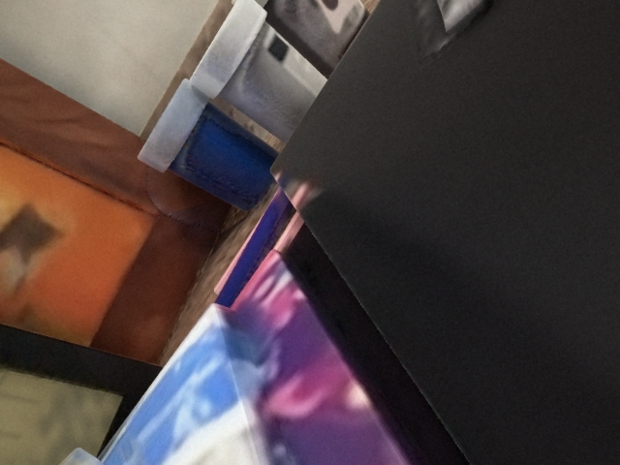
Distance from pixel x=392, y=91 to the white jar at x=241, y=58 (inches)?

3.0

Say the depth of the blue jar at x=232, y=173. Give it in inches.

6.8

Work out how far pixel x=300, y=444 is from the blue jar at x=232, y=173. Give it in inches.

5.3

